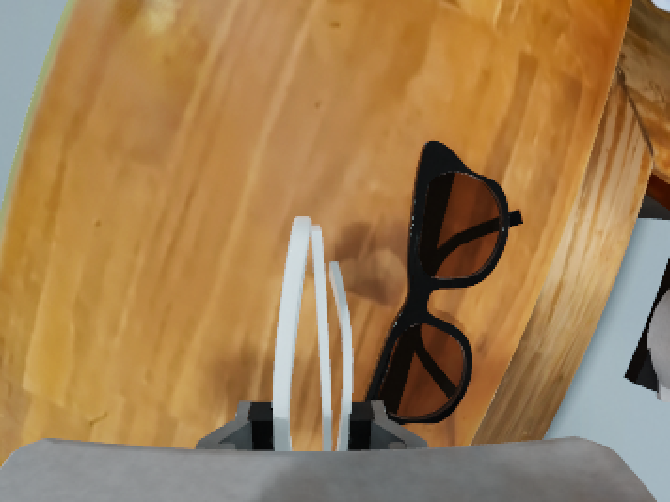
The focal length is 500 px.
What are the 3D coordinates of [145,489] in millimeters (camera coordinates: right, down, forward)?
(-52, 65, 120)

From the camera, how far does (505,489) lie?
125 millimetres

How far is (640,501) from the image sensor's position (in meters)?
0.107

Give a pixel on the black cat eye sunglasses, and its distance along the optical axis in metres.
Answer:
(414, 382), 0.267 metres

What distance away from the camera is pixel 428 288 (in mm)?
259

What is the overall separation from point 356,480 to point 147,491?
5.9 centimetres

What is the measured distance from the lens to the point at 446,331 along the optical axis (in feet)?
0.863

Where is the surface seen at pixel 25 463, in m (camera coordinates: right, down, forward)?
(-0.095, 0.064, 0.124)

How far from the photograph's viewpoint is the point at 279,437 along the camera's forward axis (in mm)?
180

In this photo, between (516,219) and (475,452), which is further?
(516,219)

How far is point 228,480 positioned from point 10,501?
64mm

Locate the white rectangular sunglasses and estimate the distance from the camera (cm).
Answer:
(283,433), 18.0 cm

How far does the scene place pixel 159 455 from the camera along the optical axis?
0.136 metres

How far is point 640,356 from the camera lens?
0.538 meters

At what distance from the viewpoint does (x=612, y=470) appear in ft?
0.408

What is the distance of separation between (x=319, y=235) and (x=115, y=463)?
0.097m

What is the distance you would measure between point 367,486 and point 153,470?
6.2cm
